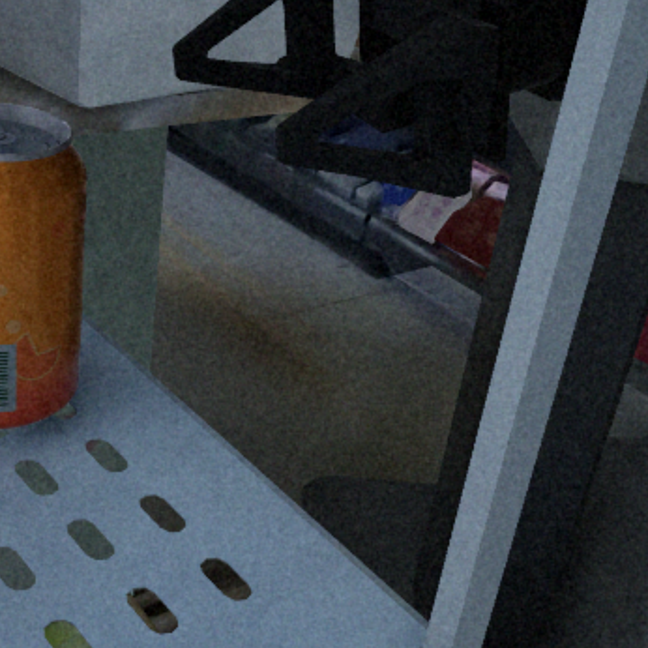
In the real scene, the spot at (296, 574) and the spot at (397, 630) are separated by 4.0 cm, point to point.
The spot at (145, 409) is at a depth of 44.9 cm.
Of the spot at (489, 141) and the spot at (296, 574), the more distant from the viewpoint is the spot at (489, 141).
